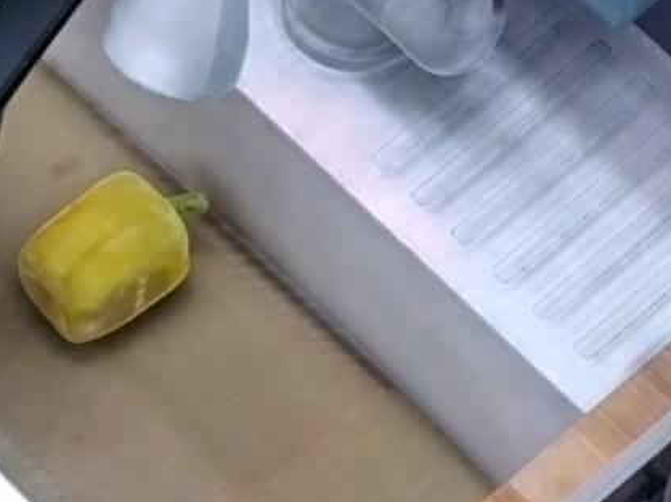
Operator: Quick one: depth of the tap lever @ (437, 23)?
Robot: 4.7 feet
Operator: Tell me how far into the scene the yellow bell pepper @ (116, 241) sits, measured from the camera.
Robot: 5.0 feet
Operator: The faucet @ (159, 8) is how far from the camera?
Robot: 4.2 feet
Operator: What's the camera depth reading for the spot at (198, 337)?
Robot: 5.1 feet
